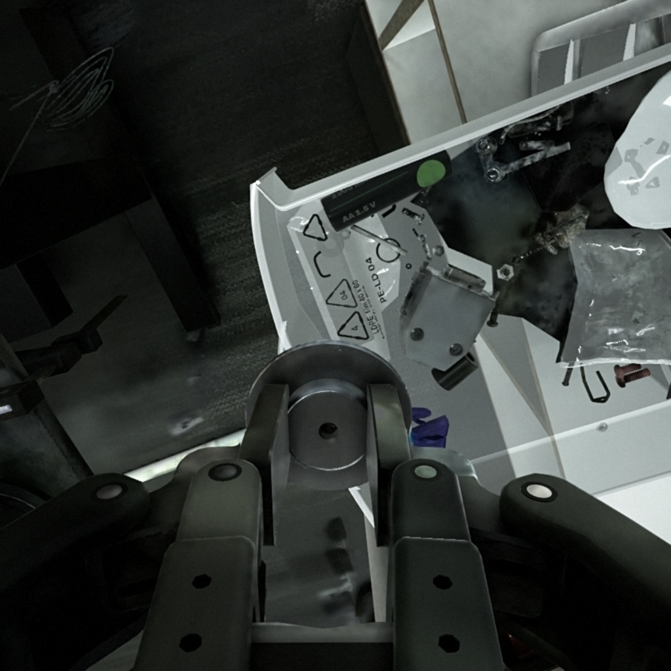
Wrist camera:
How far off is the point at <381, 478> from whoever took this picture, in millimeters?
108
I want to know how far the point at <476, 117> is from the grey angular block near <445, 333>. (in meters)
0.159
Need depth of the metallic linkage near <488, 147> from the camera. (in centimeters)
20.1
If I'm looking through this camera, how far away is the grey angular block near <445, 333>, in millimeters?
222
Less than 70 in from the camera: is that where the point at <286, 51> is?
Yep
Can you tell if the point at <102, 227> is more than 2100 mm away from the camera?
Nope
